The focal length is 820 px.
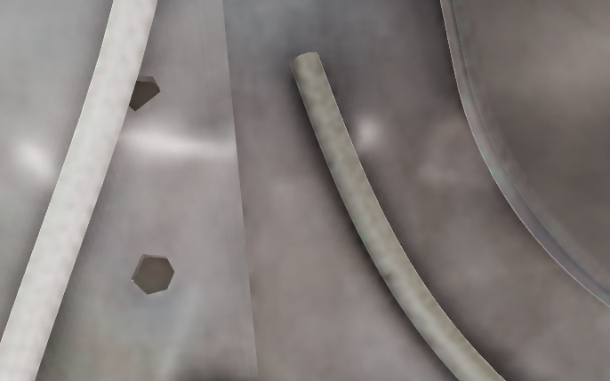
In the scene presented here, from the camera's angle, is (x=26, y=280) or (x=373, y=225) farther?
(x=373, y=225)

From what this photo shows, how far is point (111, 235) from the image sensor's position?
0.352 feet

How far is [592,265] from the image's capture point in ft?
0.38

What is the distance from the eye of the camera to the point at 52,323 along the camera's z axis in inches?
3.41

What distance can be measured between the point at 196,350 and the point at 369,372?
0.089 feet

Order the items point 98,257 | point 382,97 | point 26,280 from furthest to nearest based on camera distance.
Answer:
point 382,97 → point 98,257 → point 26,280

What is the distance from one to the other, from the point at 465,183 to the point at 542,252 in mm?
15

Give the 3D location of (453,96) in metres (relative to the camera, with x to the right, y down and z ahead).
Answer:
(0.023, -0.014, 0.129)

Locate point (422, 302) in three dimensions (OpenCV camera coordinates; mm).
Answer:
(16, 16, 115)

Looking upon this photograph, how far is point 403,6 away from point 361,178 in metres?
0.03

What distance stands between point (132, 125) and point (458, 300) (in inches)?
2.09

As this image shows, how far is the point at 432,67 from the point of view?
0.13m

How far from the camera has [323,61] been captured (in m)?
0.13

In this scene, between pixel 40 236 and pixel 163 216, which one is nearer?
pixel 40 236

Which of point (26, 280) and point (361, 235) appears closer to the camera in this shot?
point (26, 280)

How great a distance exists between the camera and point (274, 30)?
12.9 centimetres

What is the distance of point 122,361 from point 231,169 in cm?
2.9

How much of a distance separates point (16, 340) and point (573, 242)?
7.5 centimetres

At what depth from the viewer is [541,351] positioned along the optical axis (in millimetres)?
120

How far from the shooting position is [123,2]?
0.09 metres

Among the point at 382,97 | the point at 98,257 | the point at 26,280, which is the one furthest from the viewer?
the point at 382,97

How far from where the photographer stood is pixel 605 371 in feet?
0.39

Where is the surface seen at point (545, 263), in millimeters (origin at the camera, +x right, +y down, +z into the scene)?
(35, 11, 123)
